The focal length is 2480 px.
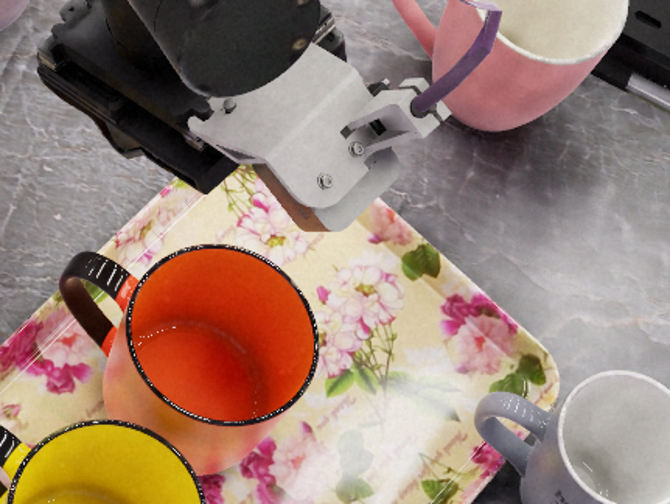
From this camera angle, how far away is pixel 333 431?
3.975 feet

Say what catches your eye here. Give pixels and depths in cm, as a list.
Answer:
- light grey mug (611, 420): 121.0 cm
- orange red mug (247, 352): 120.6 cm

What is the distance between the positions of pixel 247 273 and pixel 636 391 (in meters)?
0.193

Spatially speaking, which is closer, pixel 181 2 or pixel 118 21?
pixel 181 2

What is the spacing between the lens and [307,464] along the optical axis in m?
1.201

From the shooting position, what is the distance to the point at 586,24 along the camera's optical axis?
1.272 metres

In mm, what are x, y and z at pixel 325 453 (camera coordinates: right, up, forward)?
(-5, -98, 1206)

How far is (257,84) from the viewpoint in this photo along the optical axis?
90.5 centimetres

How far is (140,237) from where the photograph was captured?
1221 millimetres

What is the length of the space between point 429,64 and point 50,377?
10.83 inches

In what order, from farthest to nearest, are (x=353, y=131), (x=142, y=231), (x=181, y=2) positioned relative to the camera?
1. (x=142, y=231)
2. (x=353, y=131)
3. (x=181, y=2)

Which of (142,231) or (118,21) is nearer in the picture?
(118,21)

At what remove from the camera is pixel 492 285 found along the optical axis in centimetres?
127.0

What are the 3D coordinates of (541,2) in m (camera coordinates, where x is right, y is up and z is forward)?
(0.107, 0.130, 1.293)

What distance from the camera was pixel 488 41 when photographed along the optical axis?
36.14 inches

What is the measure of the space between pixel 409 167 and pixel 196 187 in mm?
308

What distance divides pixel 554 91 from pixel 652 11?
4.61 inches

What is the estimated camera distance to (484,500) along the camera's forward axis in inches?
48.15
